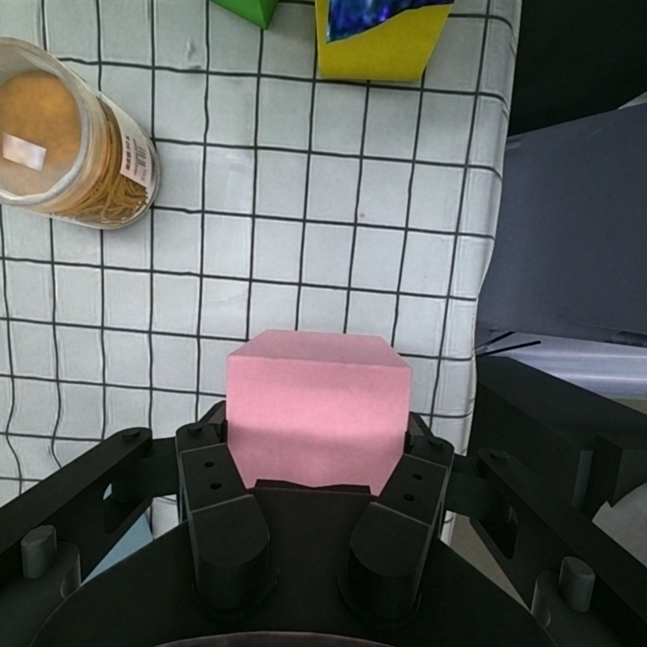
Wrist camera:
* **the spot at pixel (x=371, y=402) depth value:** 4.4 in.
* **depth to the spot at pixel (x=350, y=9):** 5.4 in.
* **lens-to-spot at pixel (x=628, y=55) distance:** 11.8 in.
* **depth of the spot at pixel (x=383, y=211):** 8.9 in.
* **far object the spot at pixel (x=447, y=452) vs the spot at pixel (x=589, y=11):** The spot at pixel (x=589, y=11).
